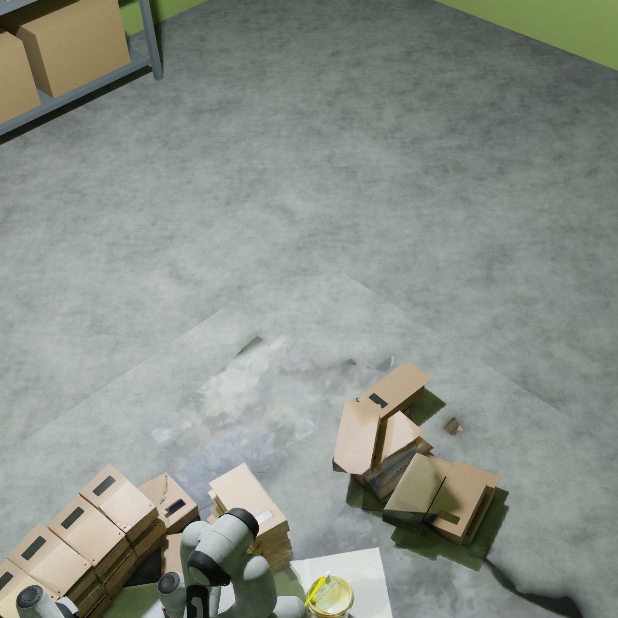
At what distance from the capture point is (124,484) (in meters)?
2.961

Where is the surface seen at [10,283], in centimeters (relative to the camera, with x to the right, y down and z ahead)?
(-134.9, -11.5, 414.4)

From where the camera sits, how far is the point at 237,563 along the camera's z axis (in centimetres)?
232.1

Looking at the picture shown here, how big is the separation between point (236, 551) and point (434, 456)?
1.128 meters

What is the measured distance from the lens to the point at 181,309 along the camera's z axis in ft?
12.980

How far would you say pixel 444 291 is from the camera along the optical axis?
394.1cm

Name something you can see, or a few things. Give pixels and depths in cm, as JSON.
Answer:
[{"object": "box", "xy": [388, 453], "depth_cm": 320.4}, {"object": "round container", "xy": [337, 591], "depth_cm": 284.0}]

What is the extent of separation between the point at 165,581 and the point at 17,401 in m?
1.313

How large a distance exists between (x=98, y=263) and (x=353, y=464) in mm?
1729

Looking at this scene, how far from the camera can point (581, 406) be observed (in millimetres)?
3450

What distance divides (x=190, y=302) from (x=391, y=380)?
3.382 feet

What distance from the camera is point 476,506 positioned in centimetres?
304.9

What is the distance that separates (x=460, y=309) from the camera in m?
3.860

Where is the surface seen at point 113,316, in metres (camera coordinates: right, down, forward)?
(-0.844, 0.032, 3.951)

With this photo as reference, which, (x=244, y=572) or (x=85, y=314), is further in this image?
(x=85, y=314)

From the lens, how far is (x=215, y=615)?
2.609m

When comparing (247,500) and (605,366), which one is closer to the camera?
(247,500)

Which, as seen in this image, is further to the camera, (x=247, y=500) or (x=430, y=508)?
(x=430, y=508)
